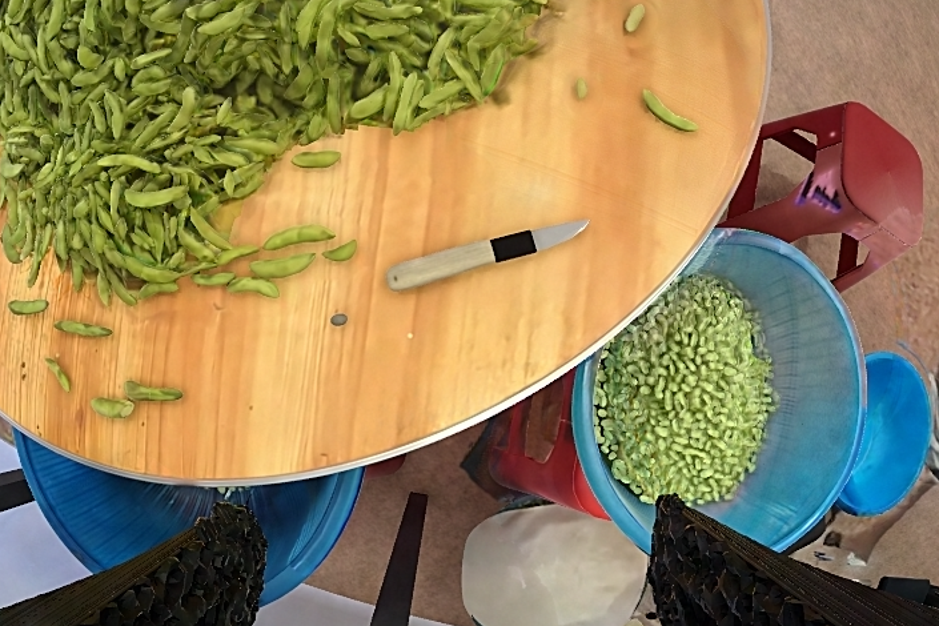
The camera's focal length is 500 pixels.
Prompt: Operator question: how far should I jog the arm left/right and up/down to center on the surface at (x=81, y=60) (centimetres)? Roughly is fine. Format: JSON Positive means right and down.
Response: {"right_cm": -30, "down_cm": -18}

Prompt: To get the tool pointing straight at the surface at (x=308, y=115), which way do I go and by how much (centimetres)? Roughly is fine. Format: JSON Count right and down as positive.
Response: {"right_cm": -12, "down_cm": -10}

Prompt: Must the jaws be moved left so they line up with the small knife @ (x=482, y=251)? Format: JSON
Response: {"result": false}

